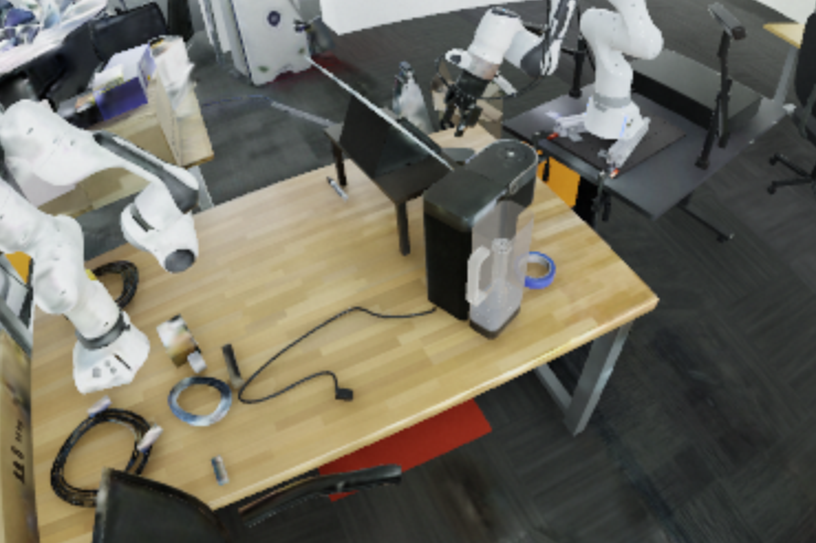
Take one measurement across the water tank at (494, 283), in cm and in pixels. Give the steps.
Physical size ≈ 28.1 cm
Edges: (488, 331), (506, 201)
Size in pixels = √((506 − 488)² + (331 − 201)²) = 131 px
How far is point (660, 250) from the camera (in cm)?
232.0
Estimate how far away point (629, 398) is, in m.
1.86
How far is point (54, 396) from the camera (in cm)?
115.1
